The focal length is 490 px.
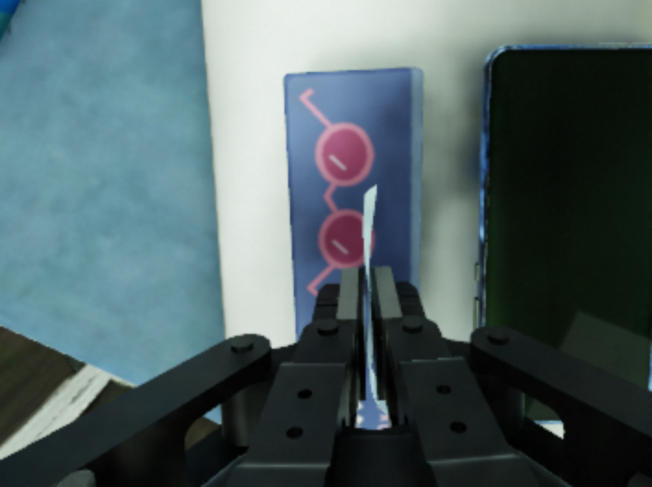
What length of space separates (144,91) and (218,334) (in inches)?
4.60

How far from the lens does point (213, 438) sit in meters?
0.116

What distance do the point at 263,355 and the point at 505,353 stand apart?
5.0 cm

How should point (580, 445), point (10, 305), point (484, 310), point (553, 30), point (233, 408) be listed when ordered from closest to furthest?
point (580, 445), point (233, 408), point (553, 30), point (484, 310), point (10, 305)

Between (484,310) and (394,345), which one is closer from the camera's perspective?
(394,345)

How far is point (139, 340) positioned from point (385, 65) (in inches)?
6.75

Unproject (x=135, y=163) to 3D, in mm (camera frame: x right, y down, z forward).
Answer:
(-84, -38, 222)

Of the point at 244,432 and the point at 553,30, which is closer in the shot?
the point at 244,432

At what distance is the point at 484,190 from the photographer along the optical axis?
19.1 cm

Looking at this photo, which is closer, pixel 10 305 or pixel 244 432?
pixel 244 432

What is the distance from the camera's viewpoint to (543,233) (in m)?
0.195

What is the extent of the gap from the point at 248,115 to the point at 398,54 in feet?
0.216

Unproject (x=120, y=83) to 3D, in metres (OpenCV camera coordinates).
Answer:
(-0.089, -0.071, 0.212)

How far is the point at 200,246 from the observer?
23.2 cm

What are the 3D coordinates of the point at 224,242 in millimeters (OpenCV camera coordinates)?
(-42, -2, 215)

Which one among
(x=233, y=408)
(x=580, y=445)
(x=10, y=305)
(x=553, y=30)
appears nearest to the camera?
(x=580, y=445)

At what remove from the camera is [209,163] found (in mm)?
220

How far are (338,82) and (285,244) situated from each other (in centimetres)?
8.0

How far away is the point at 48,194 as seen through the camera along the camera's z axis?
0.754 ft

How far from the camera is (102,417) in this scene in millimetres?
93

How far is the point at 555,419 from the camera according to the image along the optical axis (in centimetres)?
22.0

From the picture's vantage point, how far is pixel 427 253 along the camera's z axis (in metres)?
0.209

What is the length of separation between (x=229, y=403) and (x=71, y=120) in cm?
16.8
